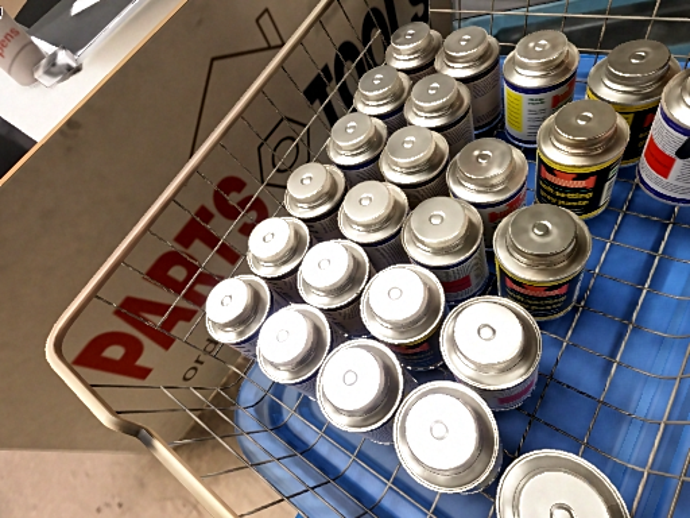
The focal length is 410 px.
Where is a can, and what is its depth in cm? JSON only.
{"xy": [303, 341], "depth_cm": 31.2}
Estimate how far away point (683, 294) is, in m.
0.34
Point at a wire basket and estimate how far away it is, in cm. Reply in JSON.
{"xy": [101, 406], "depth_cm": 27.8}
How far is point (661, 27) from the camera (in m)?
0.53
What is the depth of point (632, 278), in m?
0.37
